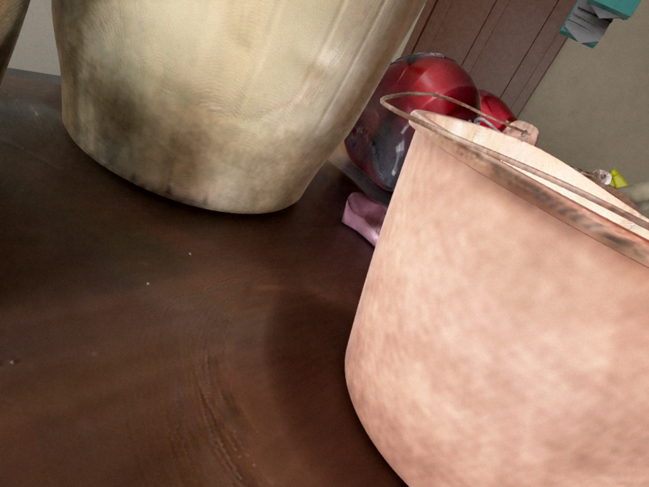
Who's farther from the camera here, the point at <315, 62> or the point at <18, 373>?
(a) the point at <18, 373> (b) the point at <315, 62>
(b)
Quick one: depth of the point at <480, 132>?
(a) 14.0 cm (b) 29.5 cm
(b)
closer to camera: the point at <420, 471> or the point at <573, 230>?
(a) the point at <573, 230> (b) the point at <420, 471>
(a)
